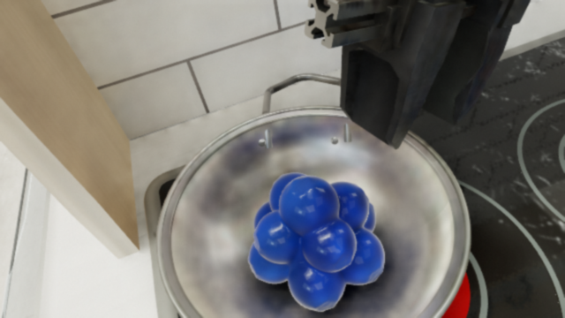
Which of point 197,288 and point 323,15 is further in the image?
point 197,288

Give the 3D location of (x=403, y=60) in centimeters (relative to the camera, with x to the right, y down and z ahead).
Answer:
(3.2, -2.6, 9.9)

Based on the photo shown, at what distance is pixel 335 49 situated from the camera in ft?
0.70

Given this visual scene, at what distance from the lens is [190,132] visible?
0.21 m

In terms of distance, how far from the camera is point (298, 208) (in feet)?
0.37

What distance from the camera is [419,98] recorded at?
110 millimetres

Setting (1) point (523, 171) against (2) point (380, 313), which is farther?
(1) point (523, 171)

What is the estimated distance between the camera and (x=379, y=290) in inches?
4.96

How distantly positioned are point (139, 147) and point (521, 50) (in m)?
0.21

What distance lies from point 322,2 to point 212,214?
9.0 centimetres

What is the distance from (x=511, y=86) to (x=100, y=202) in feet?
0.64

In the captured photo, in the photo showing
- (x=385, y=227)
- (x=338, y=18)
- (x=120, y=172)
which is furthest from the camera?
(x=120, y=172)

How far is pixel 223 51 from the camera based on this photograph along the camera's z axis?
19.2cm

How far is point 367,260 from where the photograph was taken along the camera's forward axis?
0.12 m

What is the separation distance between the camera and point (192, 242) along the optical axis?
0.14m

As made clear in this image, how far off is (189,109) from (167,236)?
101mm

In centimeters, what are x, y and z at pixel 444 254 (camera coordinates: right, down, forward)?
(4.9, 2.9, 11.3)
